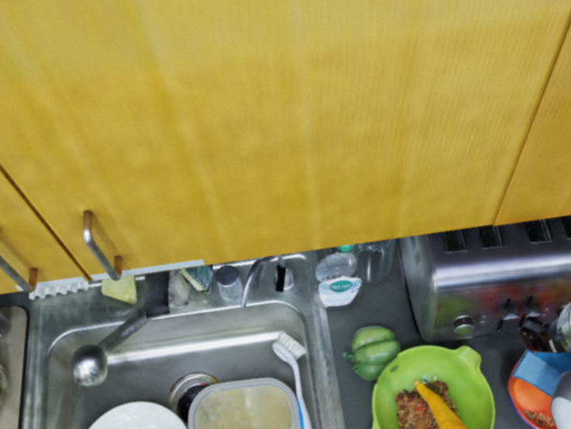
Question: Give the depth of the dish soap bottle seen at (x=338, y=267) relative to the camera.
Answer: 1065 mm

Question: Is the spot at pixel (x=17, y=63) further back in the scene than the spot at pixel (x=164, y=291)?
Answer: no

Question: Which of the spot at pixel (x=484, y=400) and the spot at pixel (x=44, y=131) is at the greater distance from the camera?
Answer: the spot at pixel (x=484, y=400)

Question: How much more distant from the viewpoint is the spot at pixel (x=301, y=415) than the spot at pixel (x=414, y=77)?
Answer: 675 mm

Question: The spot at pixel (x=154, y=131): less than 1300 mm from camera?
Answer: yes

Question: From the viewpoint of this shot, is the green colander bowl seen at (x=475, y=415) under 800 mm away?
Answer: no

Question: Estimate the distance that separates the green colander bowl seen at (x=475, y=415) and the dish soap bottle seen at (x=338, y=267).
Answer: 327 mm

